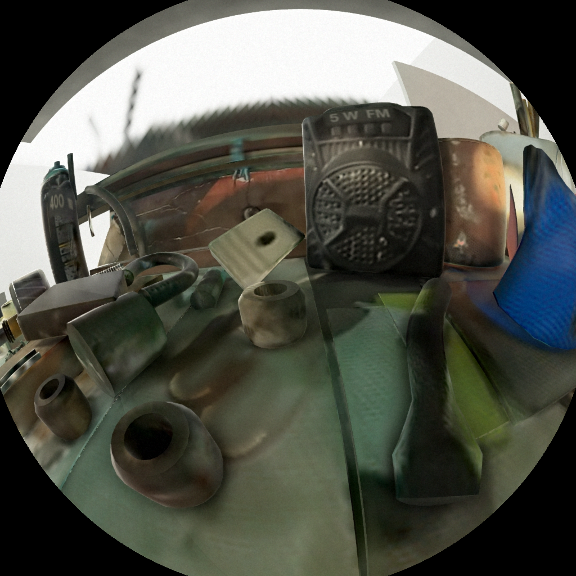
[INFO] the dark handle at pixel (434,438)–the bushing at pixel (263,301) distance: 5.7 cm
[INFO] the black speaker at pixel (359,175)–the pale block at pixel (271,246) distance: 7.6 cm
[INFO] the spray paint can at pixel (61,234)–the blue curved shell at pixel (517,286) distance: 42.4 cm
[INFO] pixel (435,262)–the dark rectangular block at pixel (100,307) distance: 16.1 cm
